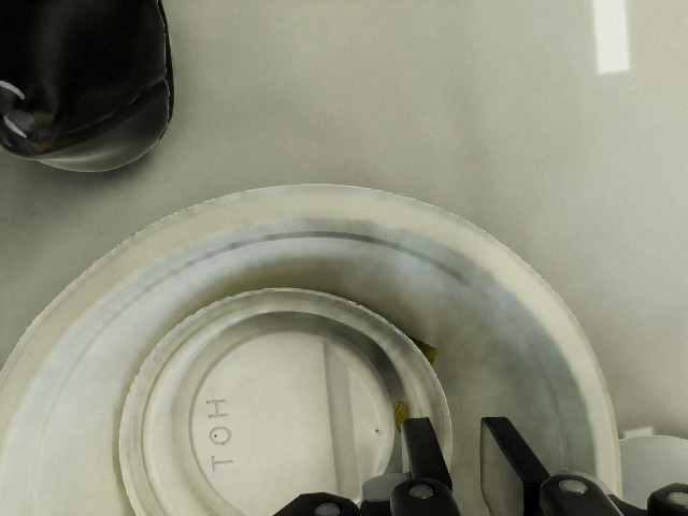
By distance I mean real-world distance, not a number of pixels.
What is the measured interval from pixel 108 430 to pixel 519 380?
0.376ft

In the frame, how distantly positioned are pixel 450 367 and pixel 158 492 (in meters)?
0.094

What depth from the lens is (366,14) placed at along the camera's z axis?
188 millimetres

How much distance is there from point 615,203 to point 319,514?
0.482 feet

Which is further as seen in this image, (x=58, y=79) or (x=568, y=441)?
(x=568, y=441)

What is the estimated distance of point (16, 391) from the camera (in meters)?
0.134

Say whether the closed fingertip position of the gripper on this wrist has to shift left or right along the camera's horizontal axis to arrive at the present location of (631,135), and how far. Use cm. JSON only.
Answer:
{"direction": "right", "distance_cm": 6.4}

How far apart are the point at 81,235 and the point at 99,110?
0.056 meters

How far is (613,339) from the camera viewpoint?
0.693 ft

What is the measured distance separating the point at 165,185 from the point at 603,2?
148 millimetres

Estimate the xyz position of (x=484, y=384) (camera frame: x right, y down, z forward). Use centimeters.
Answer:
(4.2, 3.7, 18.5)

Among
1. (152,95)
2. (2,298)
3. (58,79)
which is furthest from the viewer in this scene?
(2,298)

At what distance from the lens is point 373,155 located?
7.59 inches

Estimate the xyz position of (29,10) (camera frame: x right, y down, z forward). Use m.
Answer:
(-0.067, -0.053, 0.133)

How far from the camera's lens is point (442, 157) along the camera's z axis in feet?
0.643

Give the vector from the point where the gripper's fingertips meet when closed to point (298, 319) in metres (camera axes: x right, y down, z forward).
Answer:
(-0.043, -0.032, 0.024)

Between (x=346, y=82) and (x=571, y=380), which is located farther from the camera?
(x=346, y=82)

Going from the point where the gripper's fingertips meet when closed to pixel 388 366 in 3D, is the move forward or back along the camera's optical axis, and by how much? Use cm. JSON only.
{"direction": "forward", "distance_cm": 2.6}

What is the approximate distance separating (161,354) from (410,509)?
0.093m

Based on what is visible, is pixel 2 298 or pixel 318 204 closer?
pixel 318 204

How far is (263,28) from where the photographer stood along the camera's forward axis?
0.184 meters

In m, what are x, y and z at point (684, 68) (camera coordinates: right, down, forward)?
(0.111, -0.062, 0.203)

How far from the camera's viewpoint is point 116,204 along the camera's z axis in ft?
0.605

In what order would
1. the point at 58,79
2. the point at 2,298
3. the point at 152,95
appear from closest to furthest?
the point at 58,79
the point at 152,95
the point at 2,298

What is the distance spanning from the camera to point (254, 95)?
0.186 metres

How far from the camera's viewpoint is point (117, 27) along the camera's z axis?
0.143 metres

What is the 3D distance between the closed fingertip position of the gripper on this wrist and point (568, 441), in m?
0.029
